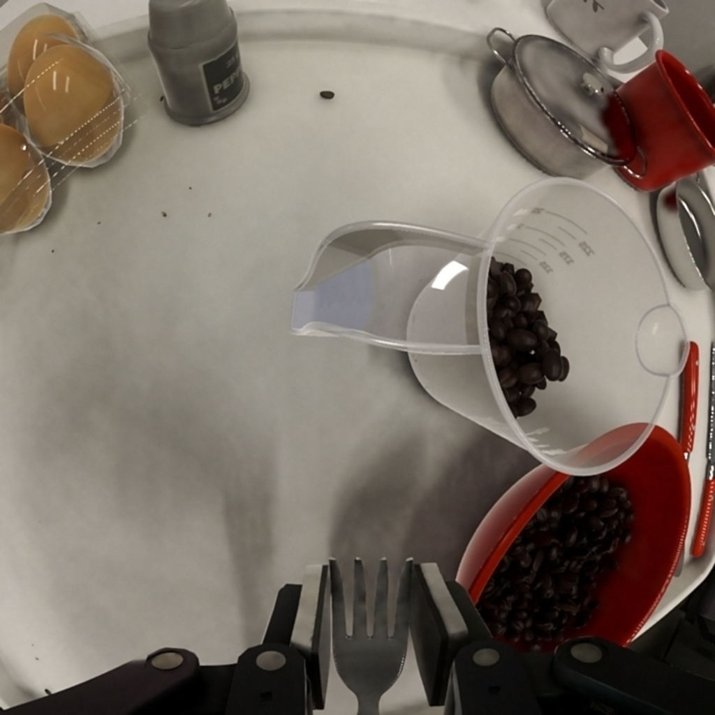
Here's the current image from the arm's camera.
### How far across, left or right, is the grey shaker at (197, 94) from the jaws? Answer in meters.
0.075m to the left, more or less.

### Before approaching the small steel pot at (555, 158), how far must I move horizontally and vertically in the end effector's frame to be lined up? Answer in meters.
Move the gripper 0.107m to the right and 0.181m up.

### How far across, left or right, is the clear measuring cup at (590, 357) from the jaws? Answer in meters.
0.091m to the right, more or less.

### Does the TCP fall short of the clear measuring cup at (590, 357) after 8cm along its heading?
no

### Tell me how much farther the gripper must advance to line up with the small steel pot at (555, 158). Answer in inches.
Approx. 2.5in.

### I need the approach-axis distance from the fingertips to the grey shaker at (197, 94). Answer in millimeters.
About 23mm along the axis.

